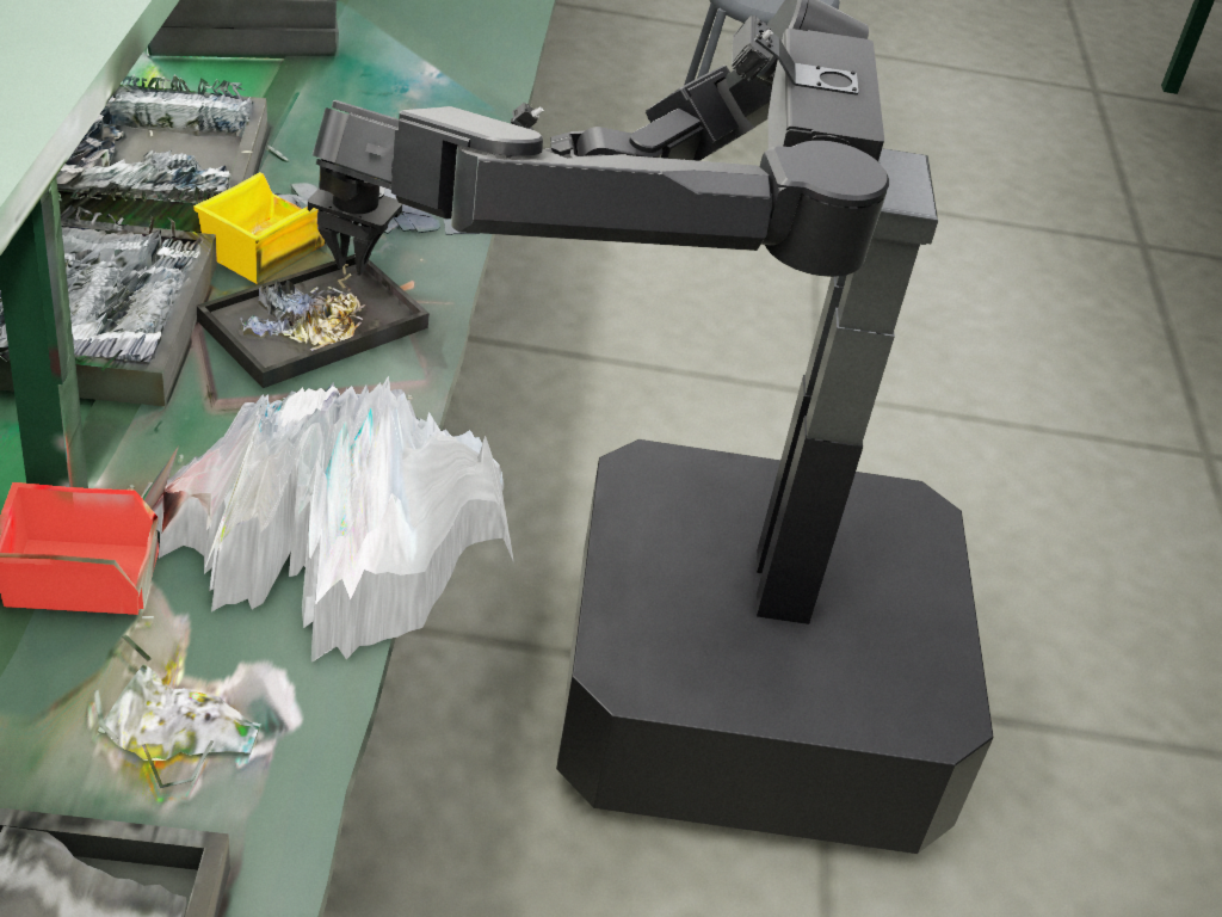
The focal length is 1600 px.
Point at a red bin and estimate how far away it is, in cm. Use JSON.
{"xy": [104, 562], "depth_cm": 153.1}
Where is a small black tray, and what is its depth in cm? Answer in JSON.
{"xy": [376, 288], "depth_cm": 203.9}
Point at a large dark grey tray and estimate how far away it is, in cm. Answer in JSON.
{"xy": [131, 386], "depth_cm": 180.7}
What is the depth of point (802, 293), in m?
3.52
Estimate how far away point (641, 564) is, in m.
2.44
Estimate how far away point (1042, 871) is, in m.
2.41
